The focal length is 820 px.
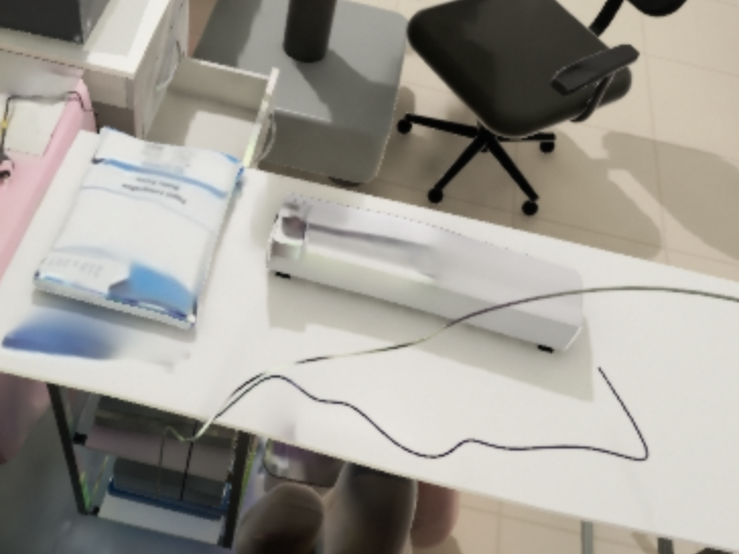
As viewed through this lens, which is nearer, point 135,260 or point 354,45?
point 135,260

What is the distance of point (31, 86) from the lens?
1.379 m

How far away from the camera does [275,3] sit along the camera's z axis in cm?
243.2

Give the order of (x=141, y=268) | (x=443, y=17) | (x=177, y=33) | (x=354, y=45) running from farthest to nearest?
(x=354, y=45)
(x=443, y=17)
(x=177, y=33)
(x=141, y=268)

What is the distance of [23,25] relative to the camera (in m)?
1.425

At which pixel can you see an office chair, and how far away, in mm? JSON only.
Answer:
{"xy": [514, 35], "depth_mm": 2207}

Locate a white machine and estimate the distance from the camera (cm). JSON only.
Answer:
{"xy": [419, 254], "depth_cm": 126.5}

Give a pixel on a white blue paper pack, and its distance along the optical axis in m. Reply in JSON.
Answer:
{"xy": [145, 232], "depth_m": 1.237}

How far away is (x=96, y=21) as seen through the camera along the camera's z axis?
1482 millimetres

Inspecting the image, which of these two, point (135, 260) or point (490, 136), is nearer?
point (135, 260)

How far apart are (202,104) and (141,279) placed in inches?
32.47

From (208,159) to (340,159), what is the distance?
0.967m

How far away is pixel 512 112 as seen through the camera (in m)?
2.024

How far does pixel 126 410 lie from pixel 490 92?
3.893ft

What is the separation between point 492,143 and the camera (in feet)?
8.130

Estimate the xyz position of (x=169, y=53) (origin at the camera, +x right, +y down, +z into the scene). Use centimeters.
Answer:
(-42.1, -47.0, 168.7)

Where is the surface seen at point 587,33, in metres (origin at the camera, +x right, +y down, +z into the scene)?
(0.597, -0.669, 2.273)

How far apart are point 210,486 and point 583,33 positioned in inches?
61.15

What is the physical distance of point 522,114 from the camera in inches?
79.83

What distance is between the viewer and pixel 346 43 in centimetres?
238.4
